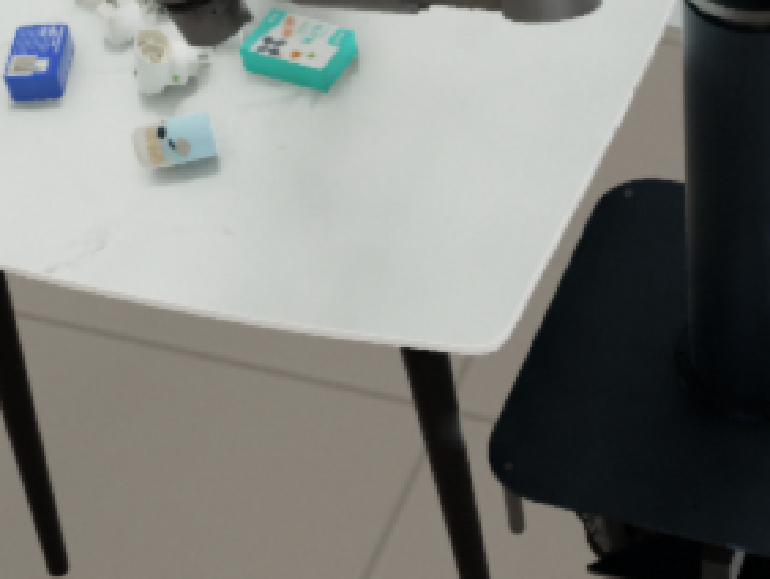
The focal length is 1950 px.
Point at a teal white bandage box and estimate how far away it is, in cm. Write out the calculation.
Position in the image: (307, 42)
Edges: (248, 36), (349, 63)
Size in pixels = sqrt((349 - 248)^2 + (63 - 36)^2) = 105 px
Physical size: about 10.7 cm
Depth = focal length * physical size / size in pixels = 1950 * 10.7 / 105 = 198.7 cm
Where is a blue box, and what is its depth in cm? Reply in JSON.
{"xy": [28, 64], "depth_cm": 198.9}
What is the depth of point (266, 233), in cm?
184.1
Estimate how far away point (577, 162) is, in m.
1.871
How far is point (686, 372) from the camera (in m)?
2.288
